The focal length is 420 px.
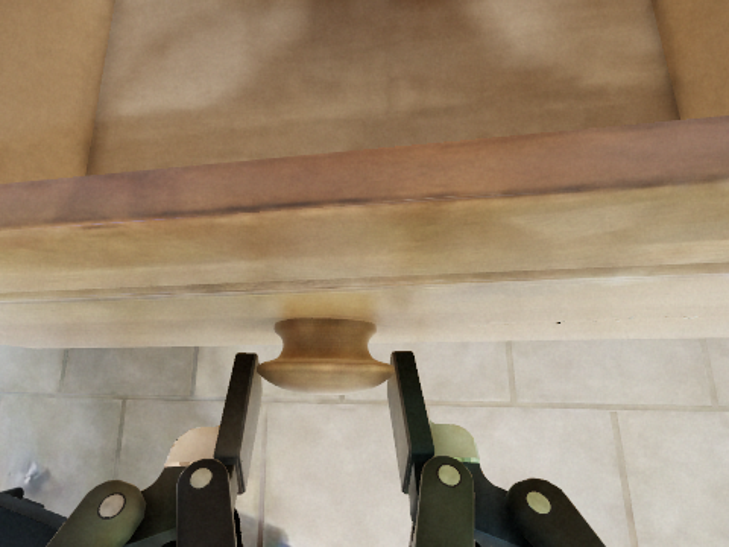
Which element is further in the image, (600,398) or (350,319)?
(600,398)

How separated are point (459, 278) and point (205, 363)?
0.84 metres

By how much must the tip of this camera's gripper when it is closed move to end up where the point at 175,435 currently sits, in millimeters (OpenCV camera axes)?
(-368, 292, 664)

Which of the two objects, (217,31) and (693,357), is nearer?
(217,31)

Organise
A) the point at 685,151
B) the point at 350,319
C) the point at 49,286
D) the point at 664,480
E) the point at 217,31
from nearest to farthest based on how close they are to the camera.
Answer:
1. the point at 685,151
2. the point at 49,286
3. the point at 350,319
4. the point at 217,31
5. the point at 664,480

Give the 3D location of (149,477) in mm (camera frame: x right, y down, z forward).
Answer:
(-428, 405, 791)

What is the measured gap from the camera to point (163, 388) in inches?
32.67

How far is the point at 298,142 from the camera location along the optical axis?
0.23 m

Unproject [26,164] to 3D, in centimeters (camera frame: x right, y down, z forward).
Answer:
(-17.5, -5.6, 20.0)

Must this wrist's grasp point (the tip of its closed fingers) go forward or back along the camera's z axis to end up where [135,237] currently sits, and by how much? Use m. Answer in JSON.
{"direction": "back", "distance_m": 0.067}

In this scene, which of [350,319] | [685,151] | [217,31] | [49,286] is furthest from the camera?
[217,31]

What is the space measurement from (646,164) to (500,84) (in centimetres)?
19.0

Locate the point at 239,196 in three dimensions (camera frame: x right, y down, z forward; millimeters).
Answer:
(-22, -13, 70)

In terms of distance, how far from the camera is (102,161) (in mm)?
243

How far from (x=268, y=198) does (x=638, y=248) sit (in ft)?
0.21

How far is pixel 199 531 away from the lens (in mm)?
85

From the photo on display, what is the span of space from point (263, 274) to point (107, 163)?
0.22 meters

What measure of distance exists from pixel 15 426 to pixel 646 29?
118.1cm

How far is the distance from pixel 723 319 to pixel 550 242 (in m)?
0.10

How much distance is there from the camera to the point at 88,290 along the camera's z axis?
0.09m

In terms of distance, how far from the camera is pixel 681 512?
2.333 ft

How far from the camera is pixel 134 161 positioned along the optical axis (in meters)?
0.24

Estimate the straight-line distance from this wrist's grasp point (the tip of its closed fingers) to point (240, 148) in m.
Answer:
0.15

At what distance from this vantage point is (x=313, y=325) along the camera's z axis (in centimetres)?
12.3

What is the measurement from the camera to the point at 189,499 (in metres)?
0.09

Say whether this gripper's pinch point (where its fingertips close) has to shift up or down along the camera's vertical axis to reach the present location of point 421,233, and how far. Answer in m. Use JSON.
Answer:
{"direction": "up", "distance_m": 0.040}

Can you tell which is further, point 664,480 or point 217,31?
point 664,480
